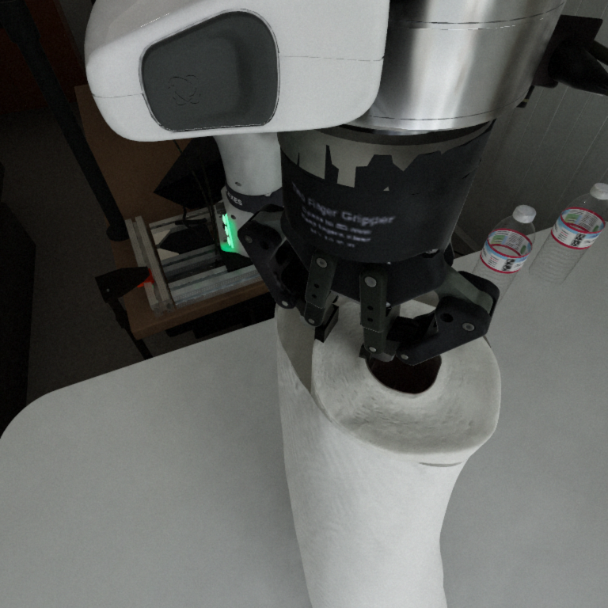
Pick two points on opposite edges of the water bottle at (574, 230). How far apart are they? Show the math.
Actual size ≈ 17.4 cm
Endpoints: (536, 283), (598, 198)
Size in the image = √((598 − 536)² + (283 − 198)²) = 105 px
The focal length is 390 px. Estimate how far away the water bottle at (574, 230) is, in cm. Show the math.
Depth = focal length × actual size ÷ size in the image = 390 × 17.4 ÷ 105 = 64.6 cm
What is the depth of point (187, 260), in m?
0.782
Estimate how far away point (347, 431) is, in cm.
21.7
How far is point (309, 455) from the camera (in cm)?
25.5
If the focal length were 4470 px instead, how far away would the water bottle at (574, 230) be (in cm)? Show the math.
Depth = focal length × actual size ÷ size in the image = 4470 × 17.4 ÷ 105 = 740.7 cm
